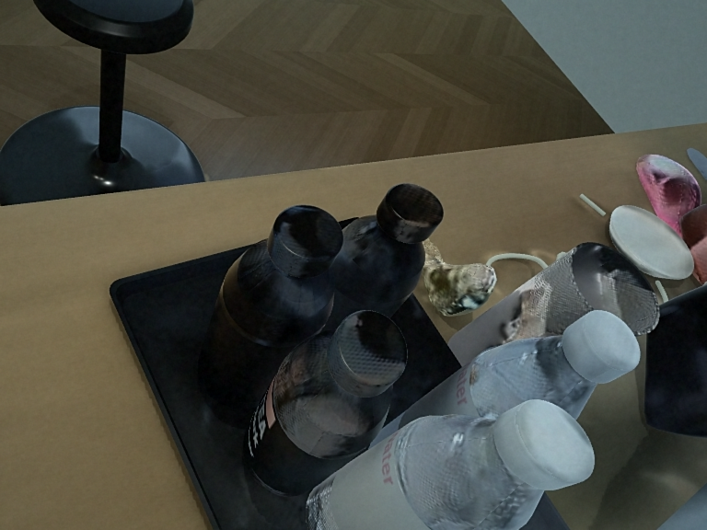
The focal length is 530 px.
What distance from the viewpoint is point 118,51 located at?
92.1 cm

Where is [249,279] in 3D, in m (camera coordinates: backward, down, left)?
(-0.290, 0.008, 0.057)

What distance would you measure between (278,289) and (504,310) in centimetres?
22.5

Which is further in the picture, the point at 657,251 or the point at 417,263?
the point at 657,251

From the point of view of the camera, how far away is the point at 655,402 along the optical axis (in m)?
0.53

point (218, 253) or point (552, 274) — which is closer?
point (552, 274)

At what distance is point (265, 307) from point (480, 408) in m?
0.13

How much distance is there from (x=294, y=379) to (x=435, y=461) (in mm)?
82

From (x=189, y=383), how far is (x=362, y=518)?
16.6 cm

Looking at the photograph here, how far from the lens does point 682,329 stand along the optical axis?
0.53 metres

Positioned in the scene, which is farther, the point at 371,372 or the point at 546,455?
the point at 371,372

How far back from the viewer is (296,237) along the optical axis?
0.27 meters

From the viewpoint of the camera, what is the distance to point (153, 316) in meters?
0.40

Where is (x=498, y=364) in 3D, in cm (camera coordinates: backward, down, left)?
(-28.6, 5.4, -7.8)

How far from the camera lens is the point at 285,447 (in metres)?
0.29

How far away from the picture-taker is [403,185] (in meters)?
0.32

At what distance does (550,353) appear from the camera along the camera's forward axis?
267 mm
